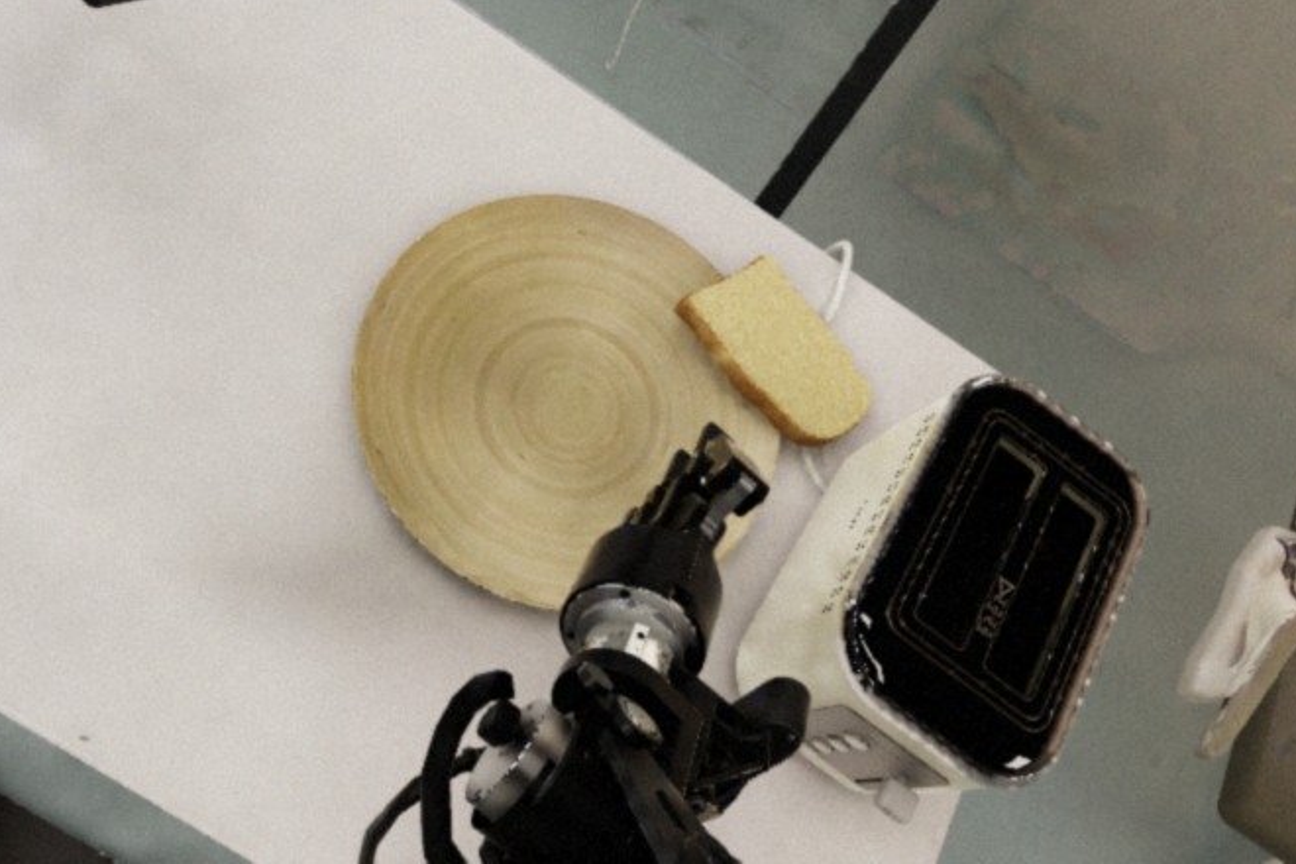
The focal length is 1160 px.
Wider than 0.06 m? I mean the bread at (741, 313).
[a] Yes
[b] No
[a] Yes
The toaster at (961, 662) is how far from the camera?
[a] 0.648 m
[b] 0.385 m
[a] 0.648 m
how far away is the bread at (741, 313) from the camera in this shot
[a] 2.451 m
[b] 0.830 m
[c] 4.214 m
[d] 1.426 m
[b] 0.830 m
